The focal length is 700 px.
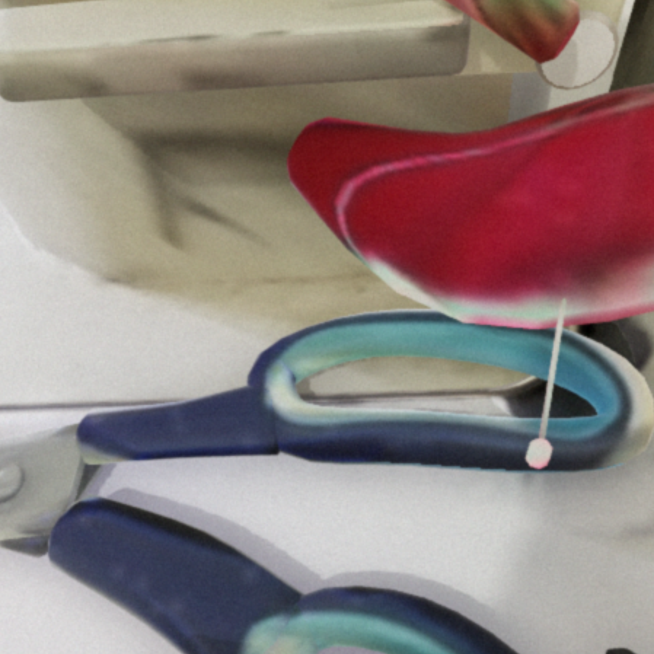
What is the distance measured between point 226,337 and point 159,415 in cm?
3.0

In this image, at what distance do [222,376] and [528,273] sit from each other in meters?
0.083

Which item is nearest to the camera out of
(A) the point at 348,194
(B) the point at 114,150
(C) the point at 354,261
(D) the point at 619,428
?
(A) the point at 348,194

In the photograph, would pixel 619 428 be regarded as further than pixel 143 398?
No

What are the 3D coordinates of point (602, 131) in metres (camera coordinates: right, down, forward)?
(0.035, -0.025, 0.089)

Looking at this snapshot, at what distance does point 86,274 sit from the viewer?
17.5cm

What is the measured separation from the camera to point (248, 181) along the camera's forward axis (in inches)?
5.92

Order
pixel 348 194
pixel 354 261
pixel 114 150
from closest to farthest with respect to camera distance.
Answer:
1. pixel 348 194
2. pixel 114 150
3. pixel 354 261

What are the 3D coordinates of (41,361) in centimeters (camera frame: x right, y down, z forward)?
(-6.4, 0.8, 15.9)

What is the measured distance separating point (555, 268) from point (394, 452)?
54mm

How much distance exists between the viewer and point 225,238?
162 millimetres

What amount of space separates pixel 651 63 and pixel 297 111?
0.072 m

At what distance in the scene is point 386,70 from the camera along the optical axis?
0.097 m

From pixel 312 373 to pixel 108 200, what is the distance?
0.058 m

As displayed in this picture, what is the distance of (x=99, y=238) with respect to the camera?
0.541ft

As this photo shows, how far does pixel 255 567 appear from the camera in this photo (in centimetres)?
11.5

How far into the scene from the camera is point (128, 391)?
152 millimetres

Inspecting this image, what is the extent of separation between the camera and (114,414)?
13.7 centimetres

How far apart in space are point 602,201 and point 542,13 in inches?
0.96

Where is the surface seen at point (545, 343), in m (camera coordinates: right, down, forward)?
(0.044, 0.003, 0.138)

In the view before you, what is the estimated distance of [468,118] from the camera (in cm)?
13.8

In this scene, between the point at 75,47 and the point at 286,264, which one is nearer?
the point at 75,47

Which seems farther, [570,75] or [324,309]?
[324,309]
